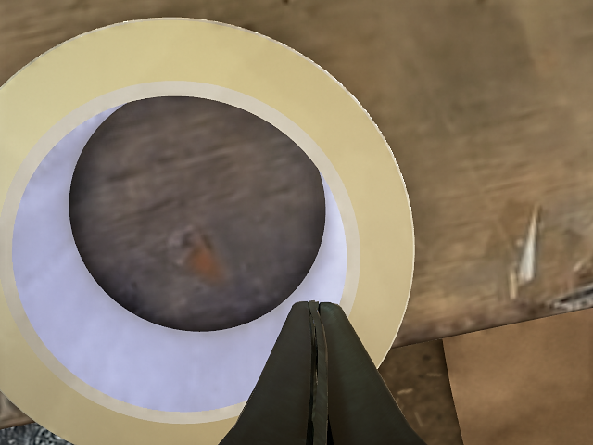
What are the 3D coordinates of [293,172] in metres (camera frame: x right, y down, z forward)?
(-0.001, -0.015, 0.198)

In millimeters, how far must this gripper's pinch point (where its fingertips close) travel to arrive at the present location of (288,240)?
105

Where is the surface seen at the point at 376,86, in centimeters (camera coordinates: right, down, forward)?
(2.3, -3.9, 19.3)

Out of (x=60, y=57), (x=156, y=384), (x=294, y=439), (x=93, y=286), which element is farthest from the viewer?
(x=93, y=286)

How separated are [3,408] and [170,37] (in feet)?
0.454

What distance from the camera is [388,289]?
0.158m

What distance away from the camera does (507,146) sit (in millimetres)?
200

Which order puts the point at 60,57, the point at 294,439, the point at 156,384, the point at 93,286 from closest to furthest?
the point at 294,439 < the point at 60,57 < the point at 156,384 < the point at 93,286

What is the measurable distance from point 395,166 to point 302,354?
0.079m

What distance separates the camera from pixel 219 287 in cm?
20.6

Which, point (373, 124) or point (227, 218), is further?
point (227, 218)

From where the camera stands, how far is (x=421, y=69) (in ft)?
0.631

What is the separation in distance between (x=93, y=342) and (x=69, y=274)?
23 millimetres

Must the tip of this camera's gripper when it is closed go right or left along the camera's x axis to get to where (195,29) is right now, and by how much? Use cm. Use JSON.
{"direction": "left", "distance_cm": 2.3}

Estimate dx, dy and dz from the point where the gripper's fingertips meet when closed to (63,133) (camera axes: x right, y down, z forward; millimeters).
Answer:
(-52, -37, 45)

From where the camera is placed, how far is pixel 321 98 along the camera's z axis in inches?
5.72

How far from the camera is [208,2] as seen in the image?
0.184 metres

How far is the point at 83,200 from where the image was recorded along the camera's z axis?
19.6 cm

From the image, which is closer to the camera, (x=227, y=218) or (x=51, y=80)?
(x=51, y=80)

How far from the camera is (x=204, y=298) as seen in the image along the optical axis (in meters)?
0.206

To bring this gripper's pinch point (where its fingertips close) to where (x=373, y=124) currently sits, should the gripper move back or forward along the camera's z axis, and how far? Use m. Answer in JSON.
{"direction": "forward", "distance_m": 0.048}

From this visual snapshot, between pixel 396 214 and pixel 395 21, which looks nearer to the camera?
pixel 396 214

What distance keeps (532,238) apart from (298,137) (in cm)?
9.8

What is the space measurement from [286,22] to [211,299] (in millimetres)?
86

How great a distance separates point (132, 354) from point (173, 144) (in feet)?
0.199

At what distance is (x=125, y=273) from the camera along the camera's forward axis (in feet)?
0.665

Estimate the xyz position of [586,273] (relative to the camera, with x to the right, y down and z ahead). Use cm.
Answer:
(9.2, 1.6, 21.2)
